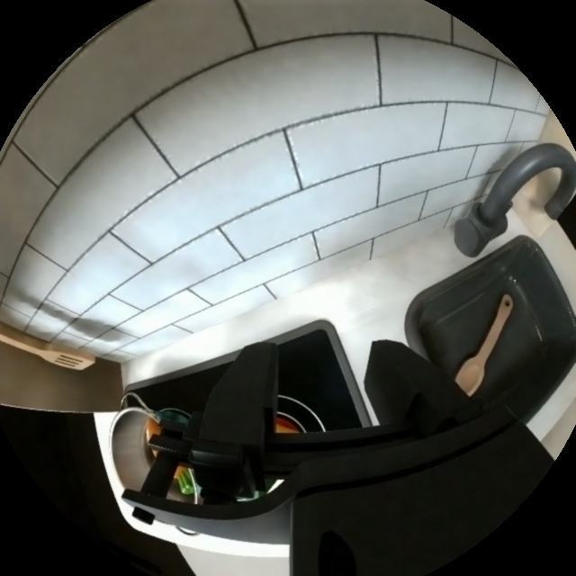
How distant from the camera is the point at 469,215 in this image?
0.15 metres

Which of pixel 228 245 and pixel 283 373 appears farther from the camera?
pixel 283 373

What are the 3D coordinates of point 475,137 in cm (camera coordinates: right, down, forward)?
(13.5, -10.8, 8.9)

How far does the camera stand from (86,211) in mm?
69

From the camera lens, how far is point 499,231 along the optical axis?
0.462 feet

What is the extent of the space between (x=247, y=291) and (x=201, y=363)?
0.09 m

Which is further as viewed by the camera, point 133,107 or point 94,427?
point 94,427

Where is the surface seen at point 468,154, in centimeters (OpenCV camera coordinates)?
(13.6, -10.1, 10.4)

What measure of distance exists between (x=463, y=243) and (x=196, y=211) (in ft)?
0.74

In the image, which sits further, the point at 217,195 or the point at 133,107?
the point at 217,195

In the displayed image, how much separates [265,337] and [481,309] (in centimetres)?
26.1

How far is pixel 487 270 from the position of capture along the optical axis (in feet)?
0.54

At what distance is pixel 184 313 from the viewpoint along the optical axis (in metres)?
0.18

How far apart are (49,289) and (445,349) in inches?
14.49

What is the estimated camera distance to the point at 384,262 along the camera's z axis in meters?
0.20

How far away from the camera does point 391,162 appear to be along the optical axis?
0.10 metres

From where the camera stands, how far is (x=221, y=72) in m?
0.05
